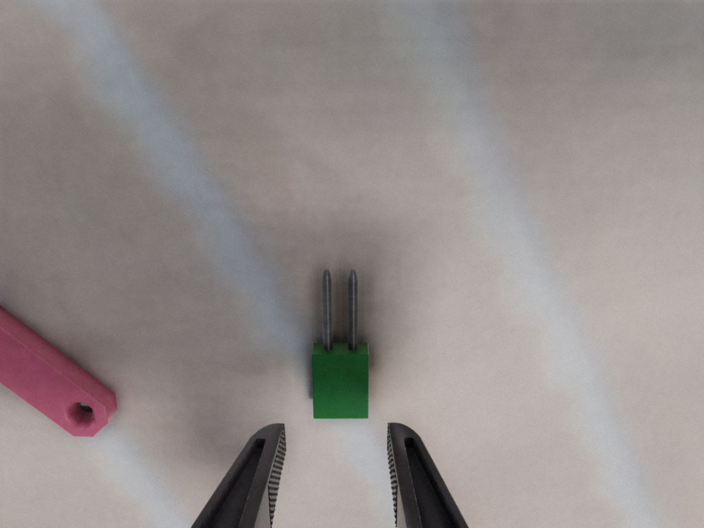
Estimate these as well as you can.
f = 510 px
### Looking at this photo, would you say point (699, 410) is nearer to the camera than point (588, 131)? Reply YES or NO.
NO

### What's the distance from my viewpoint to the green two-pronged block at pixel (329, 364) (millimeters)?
162

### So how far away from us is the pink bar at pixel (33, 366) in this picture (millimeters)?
162

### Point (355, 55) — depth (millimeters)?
139

